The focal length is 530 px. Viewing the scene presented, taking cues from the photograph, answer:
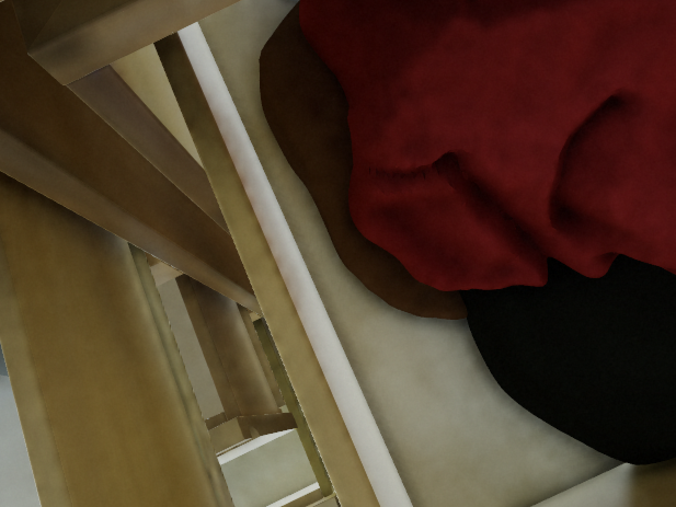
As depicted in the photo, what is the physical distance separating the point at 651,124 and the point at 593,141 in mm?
22

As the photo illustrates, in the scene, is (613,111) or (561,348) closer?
(613,111)

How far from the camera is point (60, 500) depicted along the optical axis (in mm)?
213

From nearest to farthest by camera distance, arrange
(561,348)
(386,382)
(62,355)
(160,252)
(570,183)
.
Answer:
1. (570,183)
2. (62,355)
3. (561,348)
4. (386,382)
5. (160,252)

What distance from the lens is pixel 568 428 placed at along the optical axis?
0.292 meters

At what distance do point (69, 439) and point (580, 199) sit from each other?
244 millimetres

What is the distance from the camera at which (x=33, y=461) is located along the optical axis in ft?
0.719

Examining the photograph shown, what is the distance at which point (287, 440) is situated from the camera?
32.37 inches

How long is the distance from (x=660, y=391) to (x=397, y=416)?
14.4 centimetres

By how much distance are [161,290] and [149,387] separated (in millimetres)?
345

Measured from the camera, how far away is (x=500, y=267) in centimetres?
28.5

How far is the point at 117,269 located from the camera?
1.172ft

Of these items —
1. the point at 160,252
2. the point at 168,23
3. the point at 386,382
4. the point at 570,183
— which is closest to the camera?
the point at 168,23

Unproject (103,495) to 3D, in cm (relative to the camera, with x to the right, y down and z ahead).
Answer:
(-10.3, 10.6, 23.4)

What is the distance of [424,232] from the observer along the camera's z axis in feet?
1.006

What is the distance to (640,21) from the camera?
0.679ft

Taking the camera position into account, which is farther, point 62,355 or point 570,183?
point 62,355

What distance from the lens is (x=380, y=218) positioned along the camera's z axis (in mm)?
312

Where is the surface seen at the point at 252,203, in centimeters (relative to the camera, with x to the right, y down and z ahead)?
(-3.9, -2.3, 24.1)

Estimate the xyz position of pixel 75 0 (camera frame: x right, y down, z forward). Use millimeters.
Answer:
(-97, -93, 197)

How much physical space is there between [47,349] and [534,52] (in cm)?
25.0

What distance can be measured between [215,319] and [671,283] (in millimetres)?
385

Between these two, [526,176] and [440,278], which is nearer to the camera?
[526,176]
